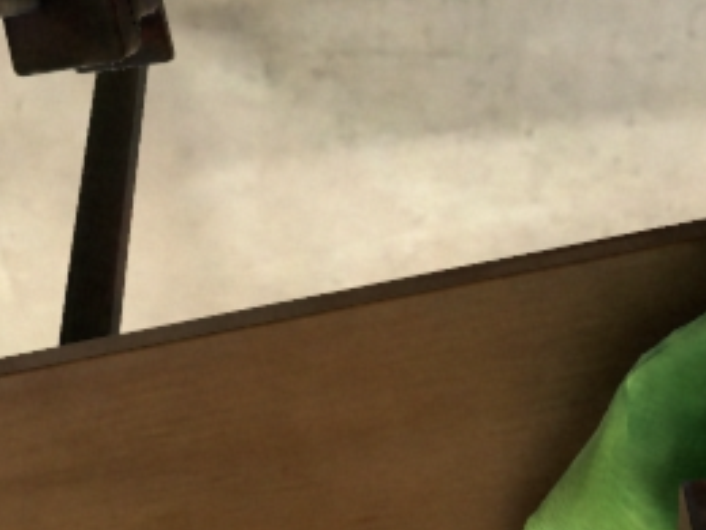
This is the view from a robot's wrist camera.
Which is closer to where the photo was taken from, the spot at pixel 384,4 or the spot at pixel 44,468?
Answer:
The spot at pixel 44,468
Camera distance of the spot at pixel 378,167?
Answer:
~39.4 inches
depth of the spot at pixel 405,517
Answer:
~11.4 inches
